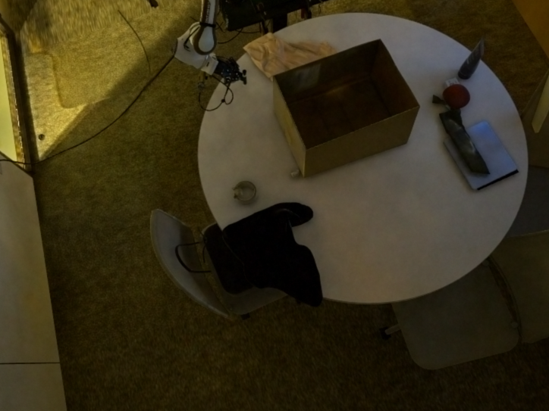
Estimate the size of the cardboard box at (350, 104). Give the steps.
Physical size ≈ 51.2 cm
Edges: (282, 129), (407, 85)
Apparent size = √((407 − 282)² + (129 − 85)²) = 133 px
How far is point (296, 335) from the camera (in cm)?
251.7
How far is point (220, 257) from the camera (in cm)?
201.9
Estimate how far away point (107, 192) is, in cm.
294.9
